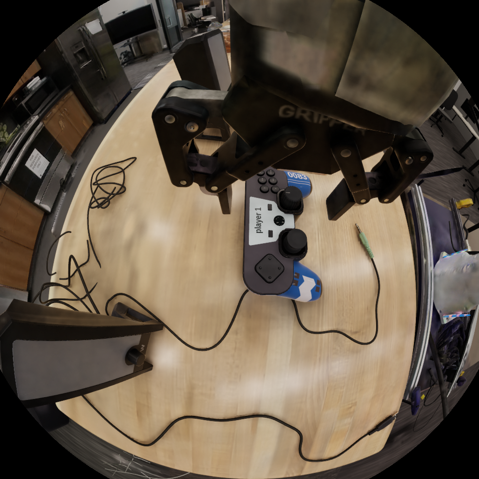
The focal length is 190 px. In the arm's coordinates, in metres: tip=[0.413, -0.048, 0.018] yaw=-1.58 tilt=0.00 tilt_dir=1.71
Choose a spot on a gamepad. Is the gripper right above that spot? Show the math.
Gamepad: pixel (270, 275)
Going straight down, the gripper lands at: (277, 218)
Gap right in the image: about -0.007 m
Gap up in the image: about -0.055 m
Image right, in the arm's axes = (cos(yaw), sin(yaw)) = (cos(-1.58), sin(-1.58)) = (-0.009, -1.000)
Image up, in the arm's axes = (-sin(yaw), cos(yaw)) = (1.000, -0.009)
Move = gap right * image right + gap up * image up = -0.007 * (-0.009, -1.000) + (-0.055) * (1.000, -0.009) = (-0.055, 0.007) m
Goal = tip + move = (0.413, -0.048) + (-0.055, 0.007) = (0.358, -0.041) m
Length of the move = sqrt((-0.055)^2 + 0.007^2) = 0.055 m
Lined up (within 0.02 m)? 0.055 >= 0.02, so no
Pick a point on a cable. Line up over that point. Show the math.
Cable: pixel (114, 194)
Going straight down, the gripper lands at: (277, 218)
Gap right in the image: about -0.224 m
Gap up in the image: about 0.048 m
Image right, in the arm's axes = (cos(yaw), sin(yaw)) = (cos(-1.58), sin(-1.58)) = (-0.009, -1.000)
Image up, in the arm's axes = (-sin(yaw), cos(yaw)) = (1.000, -0.009)
Move = gap right * image right + gap up * image up = -0.224 * (-0.009, -1.000) + 0.048 * (1.000, -0.009) = (0.050, 0.224) m
Goal = tip + move = (0.413, -0.048) + (0.050, 0.224) = (0.463, 0.176) m
Length of the move = sqrt(0.050^2 + 0.224^2) = 0.230 m
Lined up to begin with (within 0.02 m)? 0.230 >= 0.02, so no
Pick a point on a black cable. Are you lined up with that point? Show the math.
Black cable: pixel (236, 309)
Going straight down, the gripper lands at: (277, 218)
Gap right in the image: about -0.035 m
Gap up in the image: about -0.088 m
Image right, in the arm's axes = (cos(yaw), sin(yaw)) = (cos(-1.58), sin(-1.58)) = (-0.009, -1.000)
Image up, in the arm's axes = (-sin(yaw), cos(yaw)) = (1.000, -0.009)
Move = gap right * image right + gap up * image up = -0.035 * (-0.009, -1.000) + (-0.088) * (1.000, -0.009) = (-0.088, 0.036) m
Goal = tip + move = (0.413, -0.048) + (-0.088, 0.036) = (0.325, -0.012) m
Length of the move = sqrt((-0.088)^2 + 0.036^2) = 0.095 m
Lined up (within 0.02 m)? 0.095 >= 0.02, so no
